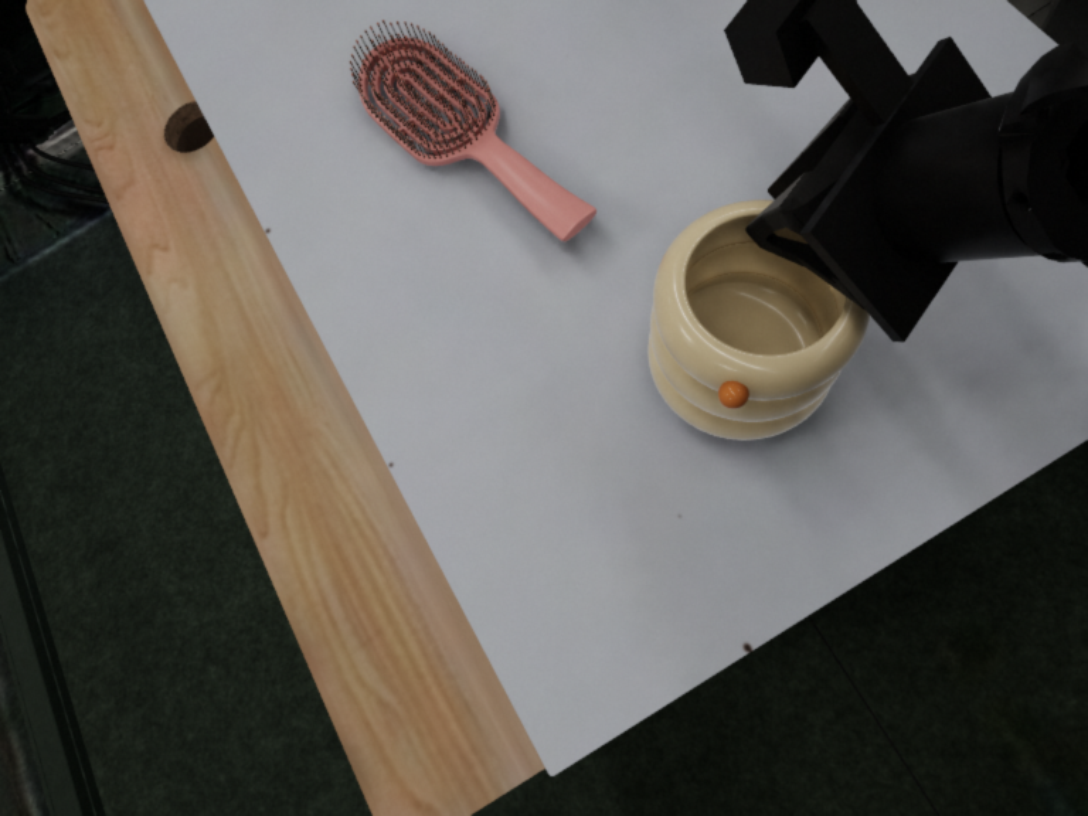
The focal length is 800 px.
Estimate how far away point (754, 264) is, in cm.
44.9
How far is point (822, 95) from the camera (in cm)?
51.8
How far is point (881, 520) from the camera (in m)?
0.430
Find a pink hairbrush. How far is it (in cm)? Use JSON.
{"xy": [568, 217], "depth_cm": 49.1}
